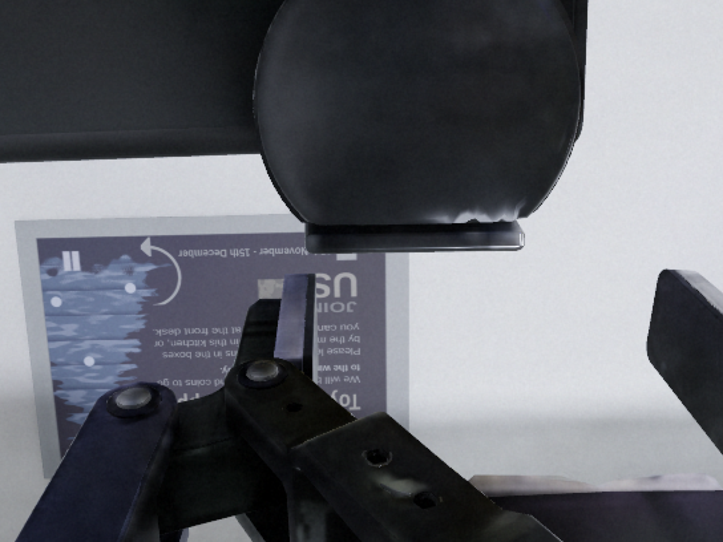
Query: What's the left-right, up-down, front-back correction to get the jaws on the spot at pixel (133, 138)?
Result: 89mm to the left / 21mm up / 60mm forward
Query: How far is it from the fingertips to the spot at pixel (81, 116)?
Result: 123mm
